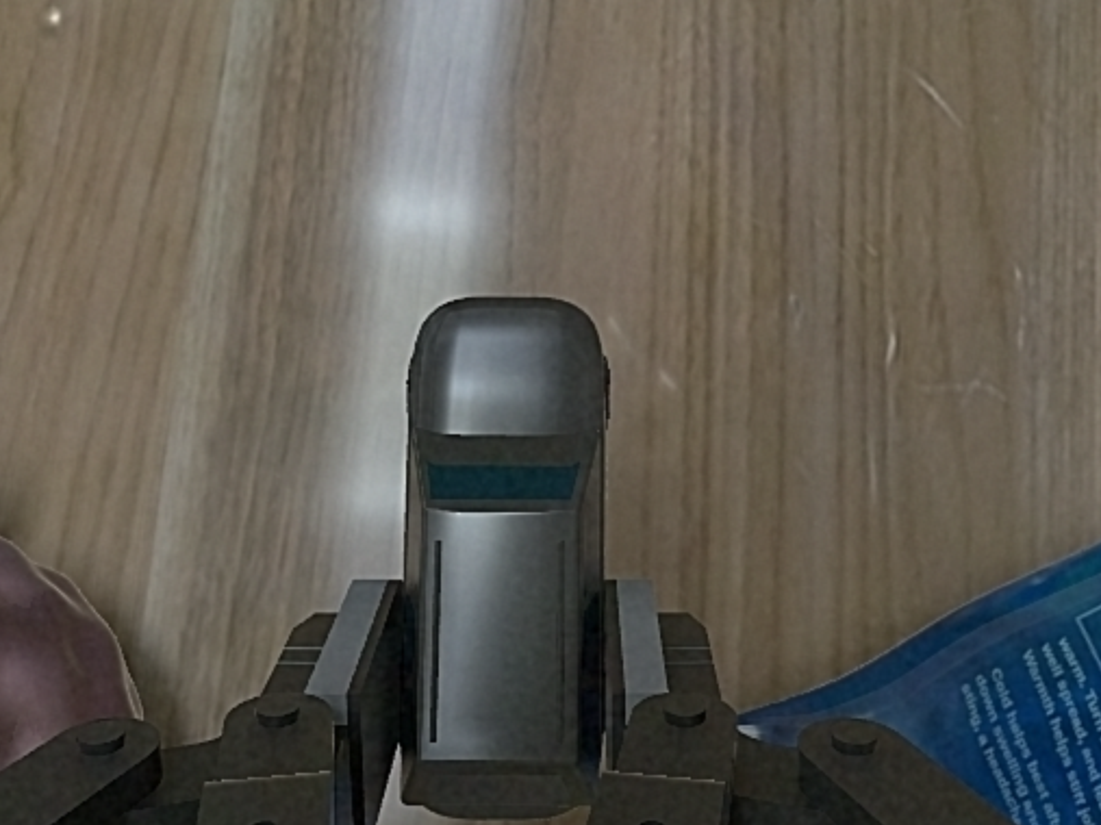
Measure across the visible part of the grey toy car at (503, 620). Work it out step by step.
Physical size ≈ 7.3 cm
Endpoints: (500, 820), (508, 295)
Apparent size = √((508 − 500)² + (820 − 295)²) = 525 px
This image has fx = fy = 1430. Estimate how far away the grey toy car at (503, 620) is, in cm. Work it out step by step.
Distance = focal length × physical size ÷ apparent size = 1430 × 7.3 ÷ 525 = 19.9 cm
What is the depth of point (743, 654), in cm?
32.7
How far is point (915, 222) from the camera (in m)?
0.35
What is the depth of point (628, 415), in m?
0.34
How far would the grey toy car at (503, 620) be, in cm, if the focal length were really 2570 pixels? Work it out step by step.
Distance = focal length × physical size ÷ apparent size = 2570 × 7.3 ÷ 525 = 35.7 cm
